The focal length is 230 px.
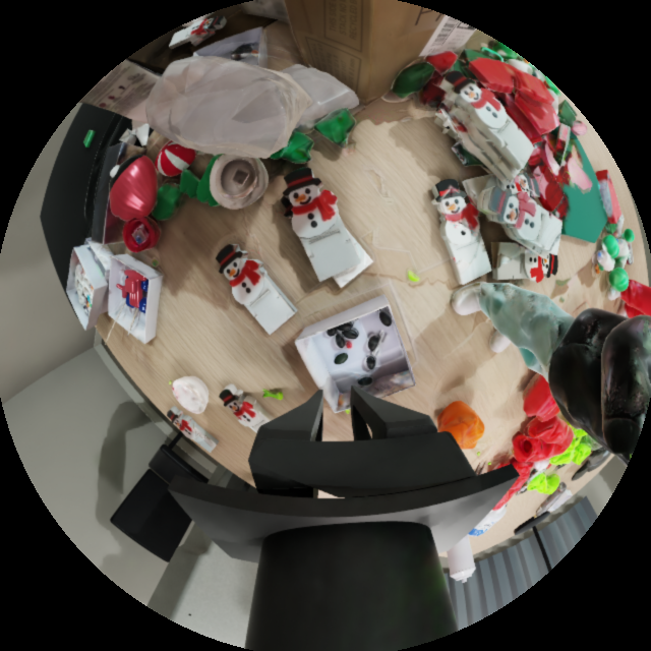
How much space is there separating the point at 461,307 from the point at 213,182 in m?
0.212

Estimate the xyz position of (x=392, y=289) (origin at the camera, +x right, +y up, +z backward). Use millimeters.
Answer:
(52, 28, -172)

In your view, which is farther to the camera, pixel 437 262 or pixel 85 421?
pixel 85 421

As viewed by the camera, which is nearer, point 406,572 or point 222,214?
point 406,572

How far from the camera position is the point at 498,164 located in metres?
0.102

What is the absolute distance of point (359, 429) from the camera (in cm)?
12.2

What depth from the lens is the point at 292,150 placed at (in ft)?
0.427

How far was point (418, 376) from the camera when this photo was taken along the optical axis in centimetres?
19.3

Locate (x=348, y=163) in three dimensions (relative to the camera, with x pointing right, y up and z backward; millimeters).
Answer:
(17, 123, -143)

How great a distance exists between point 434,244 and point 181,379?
0.267 meters

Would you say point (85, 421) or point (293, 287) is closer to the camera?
point (293, 287)

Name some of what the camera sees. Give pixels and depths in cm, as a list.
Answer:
- snowman clip [335,254]: 14.8 cm
- shiny red ornament [133,199]: 13.2 cm
- translucent plastic bag [219,100]: 4.4 cm

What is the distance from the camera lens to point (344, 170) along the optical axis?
0.478ft

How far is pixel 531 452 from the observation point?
0.173 m

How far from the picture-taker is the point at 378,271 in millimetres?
168

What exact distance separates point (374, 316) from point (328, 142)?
14.5cm

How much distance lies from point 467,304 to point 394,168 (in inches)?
4.71

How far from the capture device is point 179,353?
0.220 meters
